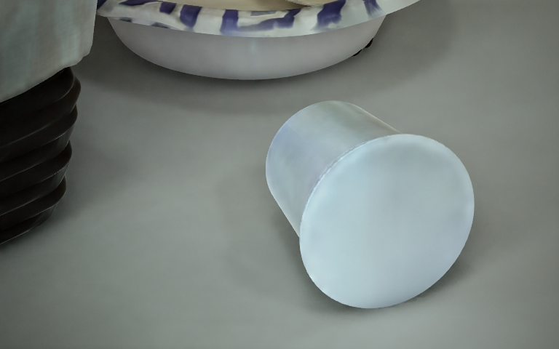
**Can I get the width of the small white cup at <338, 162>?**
59 mm

